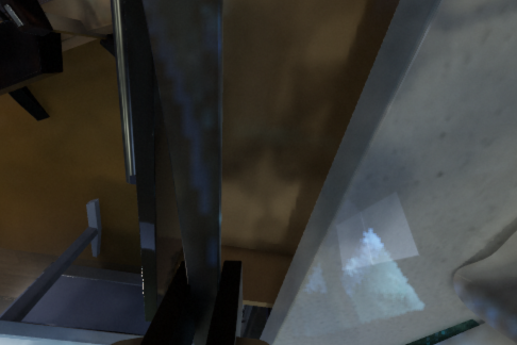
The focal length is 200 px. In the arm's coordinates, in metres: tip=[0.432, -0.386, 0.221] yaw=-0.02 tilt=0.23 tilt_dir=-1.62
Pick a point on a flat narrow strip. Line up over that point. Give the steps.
Flat narrow strip: pixel (439, 335)
Where the gripper would land: (244, 119)
Gap right in the picture ≈ 0.234 m
Gap up in the picture ≈ -0.213 m
Picture right, in the arm's axes = (cos(yaw), sin(yaw)) = (cos(-0.02), sin(-0.02)) = (1.000, -0.020)
Picture up, in the arm's axes = (-sin(yaw), cos(yaw)) = (0.020, 1.000)
Move = gap right × picture right + gap up × picture up = 0.234 × (1.000, -0.020) + (-0.213) × (0.020, 1.000) = (0.230, -0.218) m
New position = tip + move = (0.432, -0.386) + (0.230, -0.218) = (0.662, -0.604) m
Distance to move = √(0.230² + (-0.218)²) = 0.317 m
Already lined up (within 0.02 m)? 0.317 ≥ 0.02, so no
